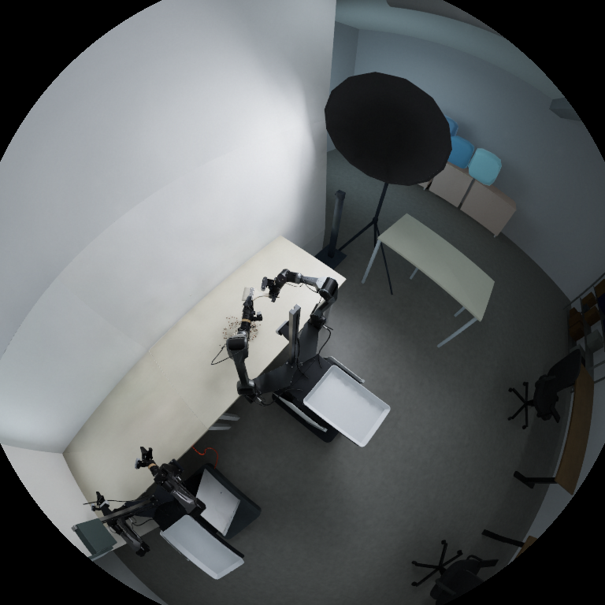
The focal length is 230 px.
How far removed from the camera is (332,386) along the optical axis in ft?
4.296

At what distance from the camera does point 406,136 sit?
1.069 meters

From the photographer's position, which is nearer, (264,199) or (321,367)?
(321,367)

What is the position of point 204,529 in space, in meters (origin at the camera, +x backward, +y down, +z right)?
(-0.776, 1.323, -0.571)

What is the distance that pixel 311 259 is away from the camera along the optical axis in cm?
179.0

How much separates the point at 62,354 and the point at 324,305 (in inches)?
60.25

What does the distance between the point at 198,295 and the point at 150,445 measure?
109.8 centimetres

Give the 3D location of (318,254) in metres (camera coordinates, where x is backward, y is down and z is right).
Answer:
(-2.779, -0.596, 0.199)

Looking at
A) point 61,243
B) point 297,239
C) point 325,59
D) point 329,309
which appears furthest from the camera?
point 297,239

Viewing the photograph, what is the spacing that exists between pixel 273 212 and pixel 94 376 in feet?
5.751

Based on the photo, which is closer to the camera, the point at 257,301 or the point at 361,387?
the point at 361,387

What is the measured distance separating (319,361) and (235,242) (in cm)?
98.0

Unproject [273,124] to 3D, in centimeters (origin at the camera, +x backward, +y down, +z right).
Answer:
(-108.2, -106.2, -17.2)

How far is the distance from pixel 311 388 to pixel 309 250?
1.703 metres

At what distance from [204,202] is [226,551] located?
6.804 feet

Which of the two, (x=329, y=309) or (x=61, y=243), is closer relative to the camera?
(x=61, y=243)

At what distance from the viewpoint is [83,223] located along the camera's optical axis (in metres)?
0.600

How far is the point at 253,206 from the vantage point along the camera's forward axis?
144.3cm

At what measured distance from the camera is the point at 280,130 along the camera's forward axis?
1147 millimetres

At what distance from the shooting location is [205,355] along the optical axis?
137.4 centimetres

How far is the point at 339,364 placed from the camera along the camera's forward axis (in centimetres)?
139.9

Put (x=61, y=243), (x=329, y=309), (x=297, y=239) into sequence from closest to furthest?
(x=61, y=243), (x=329, y=309), (x=297, y=239)

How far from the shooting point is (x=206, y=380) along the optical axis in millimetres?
1292
